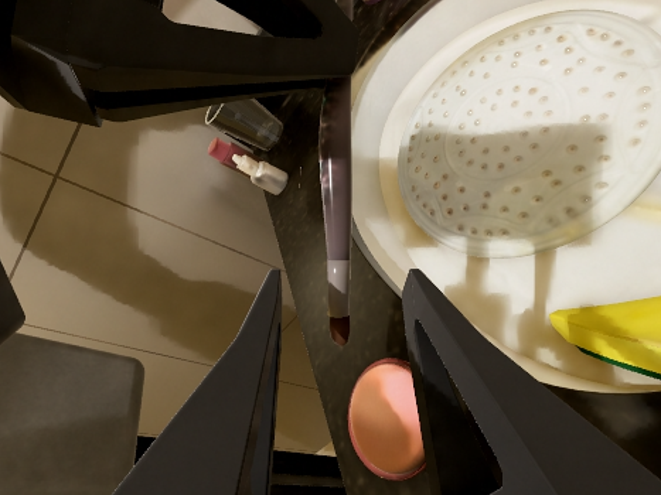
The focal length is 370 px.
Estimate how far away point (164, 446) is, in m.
0.060
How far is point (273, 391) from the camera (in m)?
0.104
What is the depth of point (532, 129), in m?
0.262
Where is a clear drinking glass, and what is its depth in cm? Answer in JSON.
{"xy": [228, 116], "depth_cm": 48.4}
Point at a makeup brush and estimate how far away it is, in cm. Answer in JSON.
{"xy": [340, 265], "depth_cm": 12.2}
